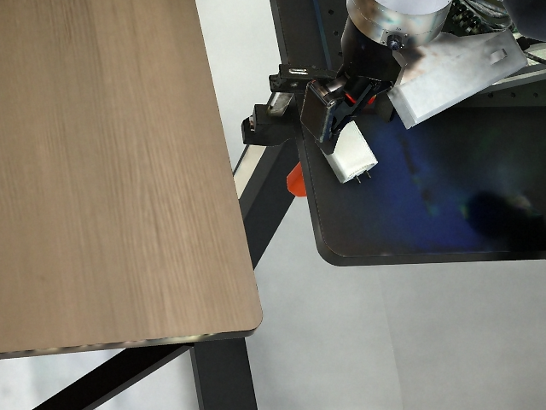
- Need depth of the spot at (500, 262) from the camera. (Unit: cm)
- 265 cm.
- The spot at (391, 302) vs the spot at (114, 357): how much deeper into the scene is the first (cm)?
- 81 cm.
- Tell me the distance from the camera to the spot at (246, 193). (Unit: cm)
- 225 cm.
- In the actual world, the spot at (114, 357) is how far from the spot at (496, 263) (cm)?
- 100 cm.
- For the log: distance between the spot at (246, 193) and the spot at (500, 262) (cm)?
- 55 cm.
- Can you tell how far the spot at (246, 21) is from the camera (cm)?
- 274 cm.
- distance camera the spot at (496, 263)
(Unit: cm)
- 265 cm.
